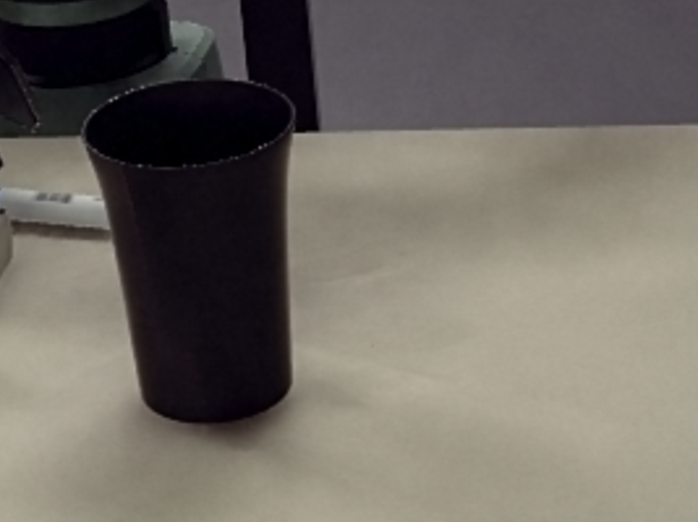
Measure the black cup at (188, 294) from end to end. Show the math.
True size ≈ 13.5 cm
Edges: (188, 78), (188, 422)
Apparent size = 422 - 78 = 344 px
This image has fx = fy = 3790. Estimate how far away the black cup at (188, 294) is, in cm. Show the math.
Distance = focal length × true size / apparent size = 3790 × 13.5 / 344 = 148.7 cm
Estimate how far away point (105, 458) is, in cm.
146.1
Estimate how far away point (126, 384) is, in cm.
151.4
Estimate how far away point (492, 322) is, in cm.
152.8
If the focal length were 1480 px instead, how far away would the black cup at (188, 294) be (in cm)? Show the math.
Distance = focal length × true size / apparent size = 1480 × 13.5 / 344 = 58.1 cm
